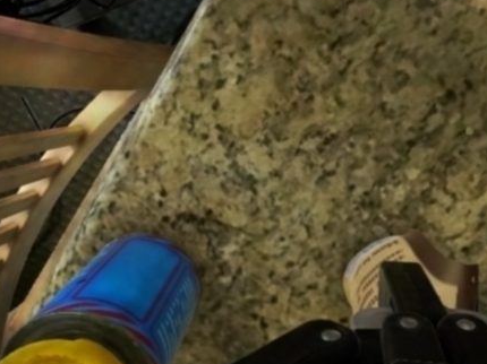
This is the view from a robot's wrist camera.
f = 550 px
left or right of the jaws: the spot at (202,113)
Return JSON. Answer: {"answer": "left"}
Looking at the wrist camera feed, what's the up/down separation between the spot at (214,70) and the gripper's pointing line, in cm? Roughly is fine. Return JSON. Use signs: + is down. Answer: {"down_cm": -6}
What's the lateral misalignment of the spot at (197,97) relative to the jaws, in cm? Roughly is fine. Return JSON. Count right as positive. Answer: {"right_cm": -9}
If I wanted my jaws lined up with the spot at (214,70), how far would I slide sideways, in cm? Roughly is fine. Return JSON. Count right as positive. Answer: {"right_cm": -8}
Which one, up or down in the camera frame, makes the tool point straight at the spot at (202,113)? Return JSON. Answer: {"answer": "up"}
What forward advance puts the fingertips level with the spot at (197,97), in cm? Roughly is fine. Return JSON. Answer: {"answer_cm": 19}
vertical distance from gripper axis to the spot at (197,97) (tool frame), in cm? Roughly is fine. Return JSON. Use signs: + is down. Answer: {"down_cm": -4}
